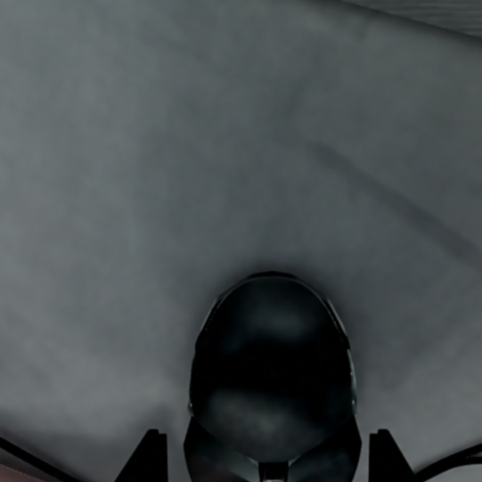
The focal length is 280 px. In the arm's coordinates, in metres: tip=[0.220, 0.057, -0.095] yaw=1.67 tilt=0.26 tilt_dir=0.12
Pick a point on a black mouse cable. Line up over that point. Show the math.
Black mouse cable: pixel (427, 475)
Going straight down, the gripper lands at: (268, 449)
Offset right in the image ~ 0.079 m
Offset up in the image ~ -0.051 m
Image right, in the arm's axes = (cos(yaw), sin(yaw)) = (cos(1.67), sin(1.67)) = (-0.099, 0.995)
Image up, in the arm's axes = (-sin(yaw), cos(yaw)) = (-0.995, -0.099)
Move = offset right * image right + offset up * image up = 0.079 * (-0.099, 0.995) + (-0.051) * (-0.995, -0.099) = (0.043, 0.084) m
Goal = tip + move = (0.220, 0.057) + (0.043, 0.084) = (0.263, 0.141) m
Distance to move = sqrt(0.043**2 + 0.084**2) = 0.094 m
Lined up before the move (within 0.02 m)? 0.094 >= 0.02, so no
